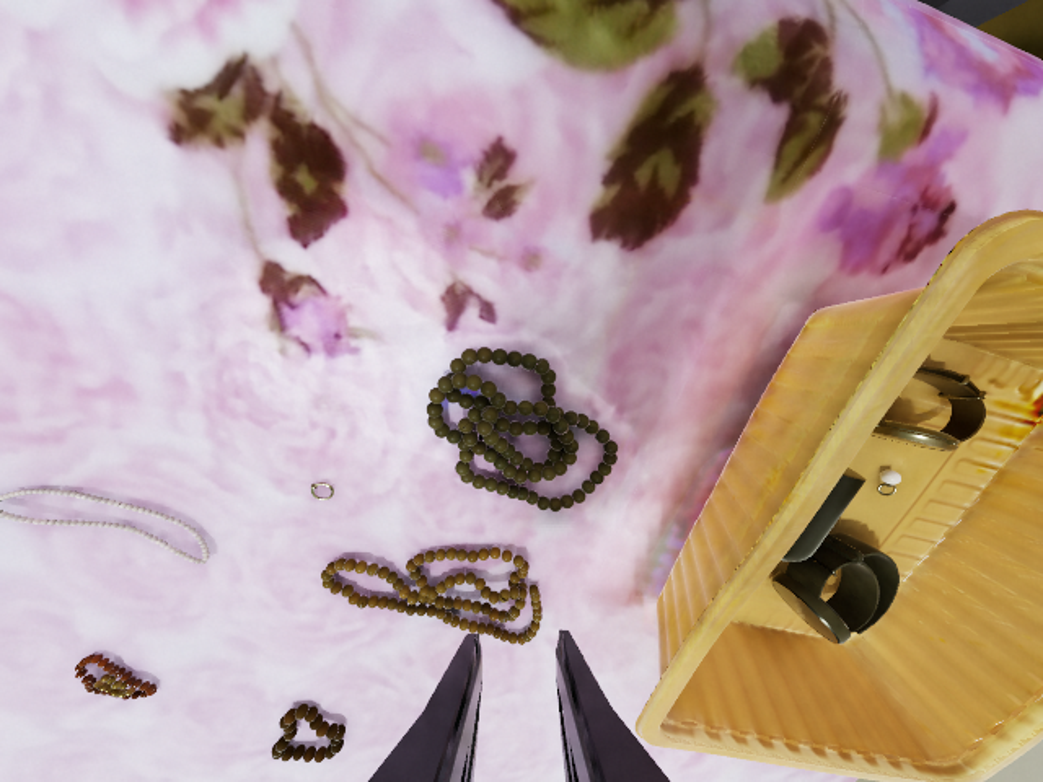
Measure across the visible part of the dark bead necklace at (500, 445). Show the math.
Actual size: about 7.0 cm
Edge pixels: (461, 479), (553, 400)
Size in pixels = sqrt((553 - 461)^2 + (479 - 400)^2) = 121 px
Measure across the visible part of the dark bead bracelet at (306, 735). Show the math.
Actual size: about 5.2 cm
Edge pixels: (282, 729), (343, 746)
Size in pixels = sqrt((343 - 282)^2 + (746 - 729)^2) = 63 px
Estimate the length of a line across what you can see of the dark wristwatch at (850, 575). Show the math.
Actual size: about 6.1 cm
Edge pixels: (803, 618), (880, 550)
Size in pixels = sqrt((880 - 803)^2 + (618 - 550)^2) = 103 px
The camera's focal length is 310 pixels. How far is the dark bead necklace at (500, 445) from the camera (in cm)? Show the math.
Distance from the camera = focal length * actual size / size in pixels = 310 * 7.0 / 121 = 17.9 cm
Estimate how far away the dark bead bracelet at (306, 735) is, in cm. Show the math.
Distance from the camera = focal length * actual size / size in pixels = 310 * 5.2 / 63 = 25.6 cm
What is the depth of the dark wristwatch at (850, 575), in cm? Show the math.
Distance from the camera = focal length * actual size / size in pixels = 310 * 6.1 / 103 = 18.4 cm
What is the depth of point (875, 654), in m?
0.223
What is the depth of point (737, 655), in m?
0.213
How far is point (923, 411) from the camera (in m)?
0.175
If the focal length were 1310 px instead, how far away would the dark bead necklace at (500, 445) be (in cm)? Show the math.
Distance from the camera = focal length * actual size / size in pixels = 1310 * 7.0 / 121 = 75.8 cm
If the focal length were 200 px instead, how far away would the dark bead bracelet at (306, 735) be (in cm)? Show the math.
Distance from the camera = focal length * actual size / size in pixels = 200 * 5.2 / 63 = 16.5 cm
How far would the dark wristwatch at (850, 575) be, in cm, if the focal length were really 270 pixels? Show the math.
Distance from the camera = focal length * actual size / size in pixels = 270 * 6.1 / 103 = 16.0 cm
